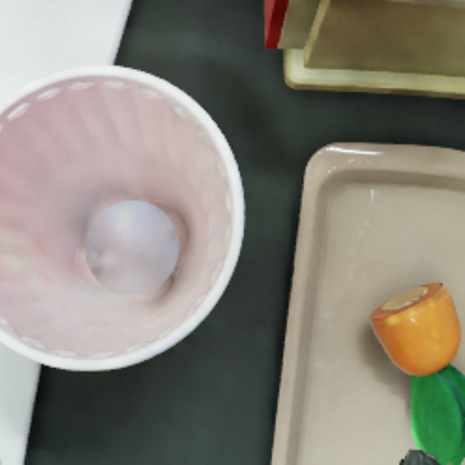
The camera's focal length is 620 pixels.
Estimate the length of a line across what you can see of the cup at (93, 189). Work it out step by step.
Physical size ~ 9.9 cm
Endpoints: (93, 65), (93, 371)
Size in the image = 371 - 65 = 306 px
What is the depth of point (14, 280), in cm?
23.3
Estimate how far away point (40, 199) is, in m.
0.258
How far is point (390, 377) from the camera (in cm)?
30.0
